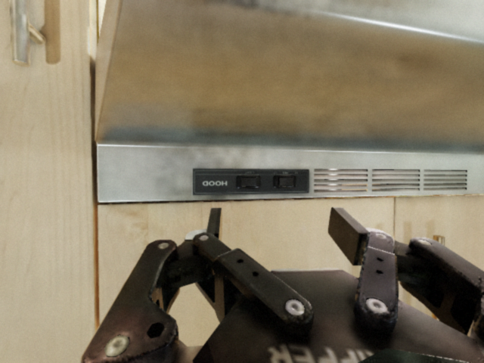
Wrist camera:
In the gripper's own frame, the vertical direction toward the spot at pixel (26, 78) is up.
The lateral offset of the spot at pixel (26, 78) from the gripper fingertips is 0.23 m to the left.
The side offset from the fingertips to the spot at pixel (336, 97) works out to 0.06 m to the right.
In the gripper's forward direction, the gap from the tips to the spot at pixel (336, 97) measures 0.06 m.
